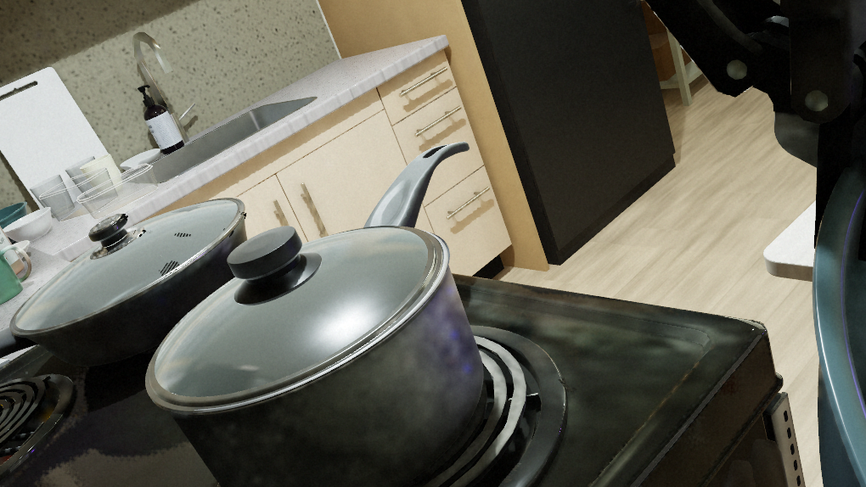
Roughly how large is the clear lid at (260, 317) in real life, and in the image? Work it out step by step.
Real size ≈ 18.6 cm
Edge pixels: (146, 375), (428, 234)
Apparent size = sqrt((428 - 146)^2 + (375 - 234)^2) = 315 px
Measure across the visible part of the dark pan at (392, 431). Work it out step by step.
Real size ≈ 16.5 cm
Edge pixels: (216, 480), (468, 323)
Apparent size = sqrt((468 - 216)^2 + (480 - 323)^2) = 297 px
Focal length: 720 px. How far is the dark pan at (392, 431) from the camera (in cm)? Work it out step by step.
Distance = focal length * real size / apparent size = 720 * 16.5 / 297 = 40.0 cm
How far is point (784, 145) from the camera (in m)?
0.181
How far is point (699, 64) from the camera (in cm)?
18.0
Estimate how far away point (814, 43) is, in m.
0.158
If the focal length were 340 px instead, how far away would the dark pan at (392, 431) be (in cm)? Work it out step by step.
Distance = focal length * real size / apparent size = 340 * 16.5 / 297 = 18.9 cm
